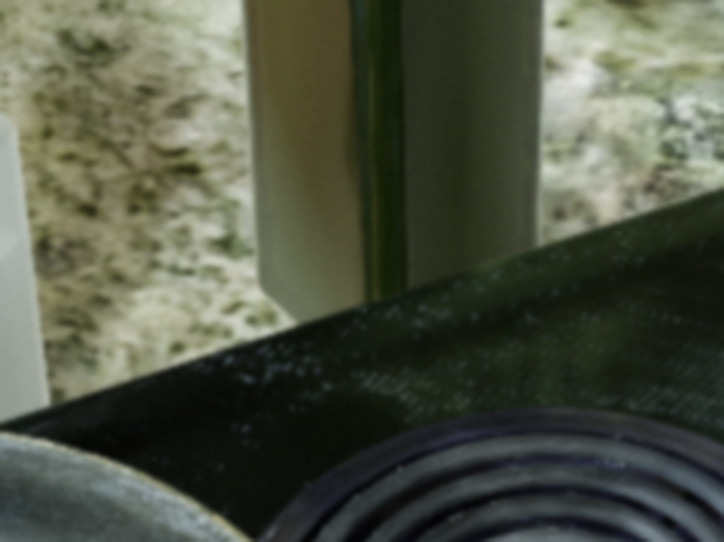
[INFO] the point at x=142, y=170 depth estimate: 1.2 meters
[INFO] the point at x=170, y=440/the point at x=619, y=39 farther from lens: The point at x=619, y=39
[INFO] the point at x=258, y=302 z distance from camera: 1.2 meters
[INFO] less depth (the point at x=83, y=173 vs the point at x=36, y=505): The point at x=36, y=505
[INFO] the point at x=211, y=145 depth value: 1.2 meters
